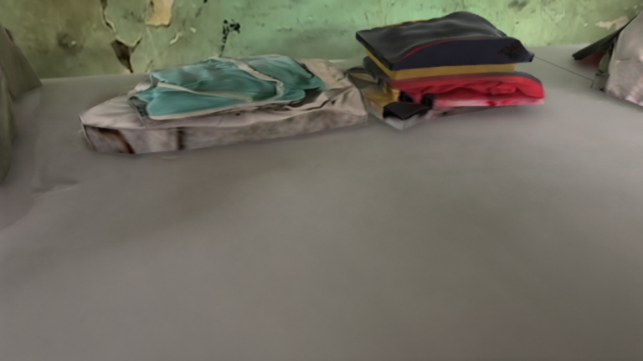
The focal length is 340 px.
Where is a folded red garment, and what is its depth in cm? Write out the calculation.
Pixel: (416, 91)
Edges: (372, 78), (546, 96)
Apparent size = √((546 - 372)² + (96 - 78)²) = 175 px
Real size ≈ 16.6 cm
Distance = focal length · real size / apparent size = 340 · 16.6 / 175 = 32.3 cm
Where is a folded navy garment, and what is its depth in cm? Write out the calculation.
Pixel: (405, 38)
Edges: (362, 44), (508, 36)
Apparent size = √((508 - 362)² + (44 - 36)²) = 146 px
Real size ≈ 16.1 cm
Distance = focal length · real size / apparent size = 340 · 16.1 / 146 = 37.5 cm
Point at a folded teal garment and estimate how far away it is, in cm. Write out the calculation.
Pixel: (177, 90)
Edges: (126, 100), (311, 72)
Apparent size = √((311 - 126)² + (100 - 72)²) = 187 px
Real size ≈ 17.2 cm
Distance = focal length · real size / apparent size = 340 · 17.2 / 187 = 31.3 cm
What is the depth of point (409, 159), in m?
0.268
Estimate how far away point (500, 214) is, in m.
0.214
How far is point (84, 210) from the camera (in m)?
0.223
